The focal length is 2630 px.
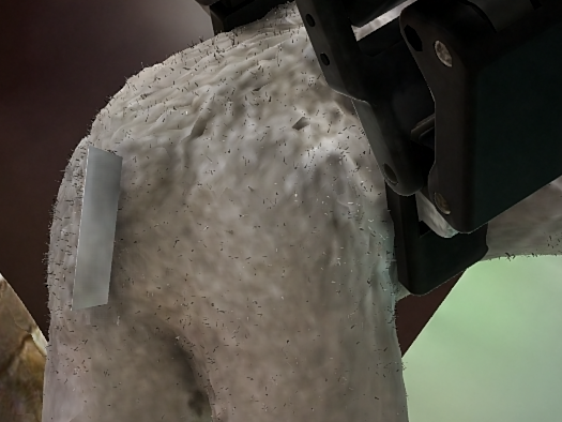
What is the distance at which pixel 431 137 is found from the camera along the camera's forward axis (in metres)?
0.54

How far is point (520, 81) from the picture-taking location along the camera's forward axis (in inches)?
19.69

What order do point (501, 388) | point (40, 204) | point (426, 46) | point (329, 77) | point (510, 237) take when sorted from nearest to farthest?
point (426, 46) → point (329, 77) → point (510, 237) → point (501, 388) → point (40, 204)

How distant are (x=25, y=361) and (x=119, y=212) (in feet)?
1.27

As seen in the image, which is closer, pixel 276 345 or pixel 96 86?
pixel 276 345

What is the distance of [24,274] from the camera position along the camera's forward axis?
1015 mm

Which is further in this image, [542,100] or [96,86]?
[96,86]

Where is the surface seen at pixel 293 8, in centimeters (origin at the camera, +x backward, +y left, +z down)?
(-59.7, -0.3, -4.6)

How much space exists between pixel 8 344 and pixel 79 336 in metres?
0.36

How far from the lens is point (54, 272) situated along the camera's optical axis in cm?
58.2

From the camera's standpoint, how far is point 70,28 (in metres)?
1.10

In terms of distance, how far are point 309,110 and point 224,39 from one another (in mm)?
34

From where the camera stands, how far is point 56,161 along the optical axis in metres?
1.05

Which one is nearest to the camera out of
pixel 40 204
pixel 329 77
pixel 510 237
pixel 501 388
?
pixel 329 77

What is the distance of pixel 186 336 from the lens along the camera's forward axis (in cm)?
56.3

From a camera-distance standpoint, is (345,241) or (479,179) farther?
(345,241)

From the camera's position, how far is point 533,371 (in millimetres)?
755

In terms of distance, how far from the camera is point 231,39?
1.898 feet

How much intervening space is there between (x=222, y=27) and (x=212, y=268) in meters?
0.07

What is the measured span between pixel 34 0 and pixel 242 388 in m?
0.58

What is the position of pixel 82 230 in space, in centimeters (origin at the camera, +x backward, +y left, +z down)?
(-55.2, 4.2, 0.4)

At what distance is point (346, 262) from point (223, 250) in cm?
2.6

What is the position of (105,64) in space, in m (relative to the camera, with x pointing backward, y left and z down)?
(-1.082, 0.072, -0.060)
